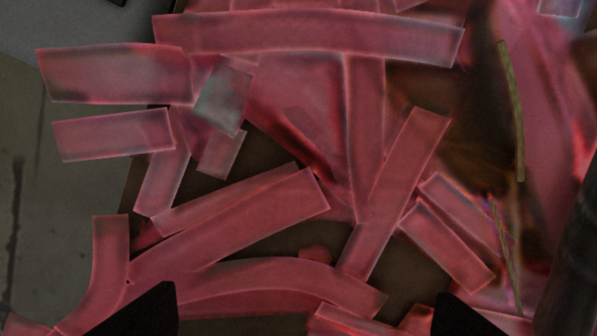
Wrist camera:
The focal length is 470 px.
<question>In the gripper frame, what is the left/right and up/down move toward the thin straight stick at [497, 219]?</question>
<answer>Right 70 millimetres, down 12 millimetres</answer>
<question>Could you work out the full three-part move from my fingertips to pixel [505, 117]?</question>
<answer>Right 69 millimetres, up 24 millimetres, forward 70 millimetres</answer>
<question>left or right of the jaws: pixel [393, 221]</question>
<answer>Right</answer>
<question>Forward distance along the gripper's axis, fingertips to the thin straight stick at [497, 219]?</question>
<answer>60 millimetres</answer>
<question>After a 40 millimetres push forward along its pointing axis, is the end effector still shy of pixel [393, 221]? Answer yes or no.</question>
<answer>Yes</answer>
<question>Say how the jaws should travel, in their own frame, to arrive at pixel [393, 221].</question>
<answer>Right 33 millimetres, down 15 millimetres, forward 62 millimetres</answer>
